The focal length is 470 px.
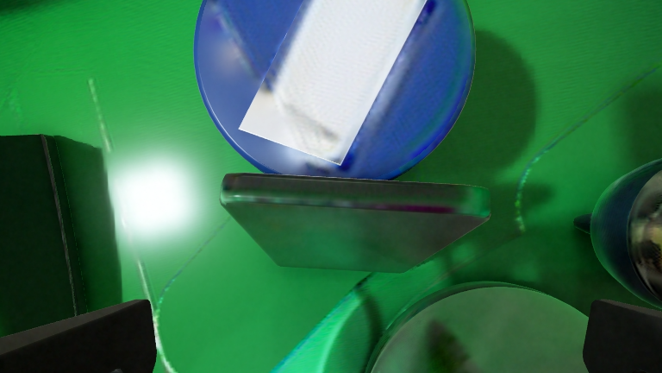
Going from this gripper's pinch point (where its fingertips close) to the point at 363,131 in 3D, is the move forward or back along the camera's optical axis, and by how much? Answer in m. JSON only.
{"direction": "forward", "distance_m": 0.049}

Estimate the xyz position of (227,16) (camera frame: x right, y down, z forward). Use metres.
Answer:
(-0.032, -0.053, 0.146)

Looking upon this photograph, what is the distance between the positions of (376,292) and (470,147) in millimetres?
107

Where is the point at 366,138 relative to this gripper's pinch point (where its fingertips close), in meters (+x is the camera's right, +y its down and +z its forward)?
(0.003, -0.044, 0.049)

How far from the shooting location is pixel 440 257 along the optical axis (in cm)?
29.0

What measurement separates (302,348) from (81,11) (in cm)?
25.2

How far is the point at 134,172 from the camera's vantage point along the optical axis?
0.29 meters

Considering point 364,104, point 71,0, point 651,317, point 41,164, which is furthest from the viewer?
point 71,0

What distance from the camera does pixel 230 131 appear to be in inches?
5.74

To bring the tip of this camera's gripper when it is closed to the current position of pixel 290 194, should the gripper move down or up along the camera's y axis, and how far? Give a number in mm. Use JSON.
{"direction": "up", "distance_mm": 27}

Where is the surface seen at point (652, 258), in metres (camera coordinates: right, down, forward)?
(0.150, 0.034, 0.218)

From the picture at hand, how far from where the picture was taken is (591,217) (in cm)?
26.9

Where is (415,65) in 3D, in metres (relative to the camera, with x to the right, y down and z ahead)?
(0.026, -0.038, 0.146)

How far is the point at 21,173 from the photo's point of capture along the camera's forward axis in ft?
0.84

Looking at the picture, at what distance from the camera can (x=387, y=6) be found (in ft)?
0.47

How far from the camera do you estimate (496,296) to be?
0.25 meters

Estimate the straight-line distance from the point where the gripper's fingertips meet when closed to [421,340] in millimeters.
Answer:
151

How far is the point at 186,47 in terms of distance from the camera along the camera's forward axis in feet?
0.96

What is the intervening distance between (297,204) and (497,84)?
0.21 m

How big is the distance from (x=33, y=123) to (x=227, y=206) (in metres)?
0.23

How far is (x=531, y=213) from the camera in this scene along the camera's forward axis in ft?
0.95

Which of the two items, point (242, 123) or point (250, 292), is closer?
point (242, 123)

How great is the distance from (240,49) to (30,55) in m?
0.22

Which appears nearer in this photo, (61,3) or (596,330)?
(596,330)

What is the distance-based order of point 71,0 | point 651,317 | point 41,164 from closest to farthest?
1. point 651,317
2. point 41,164
3. point 71,0

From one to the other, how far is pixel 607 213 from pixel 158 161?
0.26 meters

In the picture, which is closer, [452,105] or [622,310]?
[622,310]
